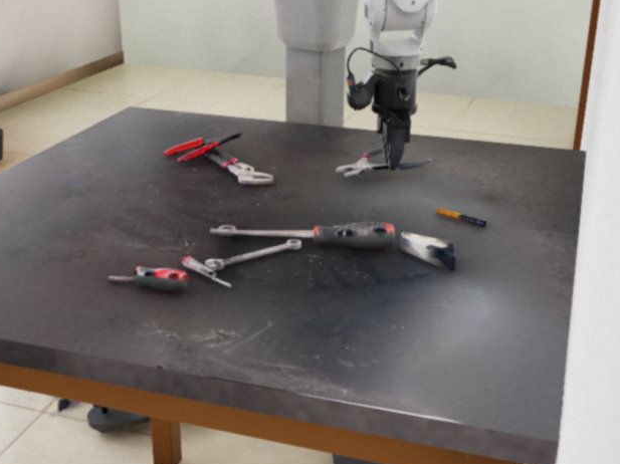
Question: Determine the additional camera distance of the slip joint pliers at [361, 164] over the small silver wrench at [217, 263]. Give it in meters.
Answer: Around 0.33 m

Question: Next: the spot at pixel [152, 445] or the water pump pliers at [245, 175], which is closer to the camera?
Answer: The water pump pliers at [245, 175]

Question: distance camera the spot at pixel [340, 125]
Give it in meters.
Answer: Around 1.97 m

Question: Report the depth value at the spot at pixel [49, 389]. Give it in meters.
Answer: Around 1.06 m

